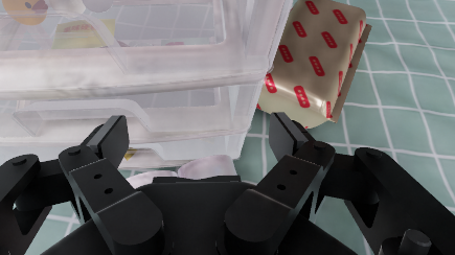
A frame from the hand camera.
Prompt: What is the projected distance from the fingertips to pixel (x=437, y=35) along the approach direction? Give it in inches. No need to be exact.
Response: 7 in.

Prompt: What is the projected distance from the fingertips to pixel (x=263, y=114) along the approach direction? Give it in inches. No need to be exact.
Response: 4 in.

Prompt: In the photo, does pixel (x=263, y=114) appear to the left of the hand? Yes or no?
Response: No.

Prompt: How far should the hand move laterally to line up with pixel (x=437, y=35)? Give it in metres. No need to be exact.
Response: Right 0.30 m.

